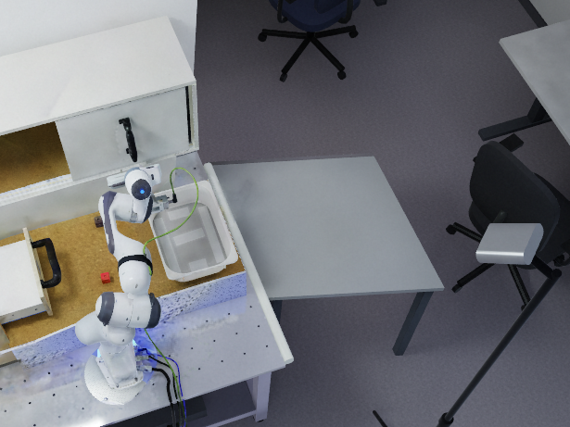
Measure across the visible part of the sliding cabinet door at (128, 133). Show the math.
Actual span ≈ 49.7 cm
Edges: (64, 151), (189, 117)
Apparent span = √((189 − 64)² + (151 − 117)²) = 130 px
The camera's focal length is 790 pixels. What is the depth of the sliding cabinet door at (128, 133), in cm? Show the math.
Distance = focal length × actual span / apparent span = 790 × 49.7 / 130 = 302.0 cm
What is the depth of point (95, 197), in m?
3.27
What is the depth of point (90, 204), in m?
3.30
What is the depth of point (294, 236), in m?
3.50
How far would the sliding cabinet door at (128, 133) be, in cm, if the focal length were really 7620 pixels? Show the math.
Distance = focal length × actual span / apparent span = 7620 × 49.7 / 130 = 2913.2 cm
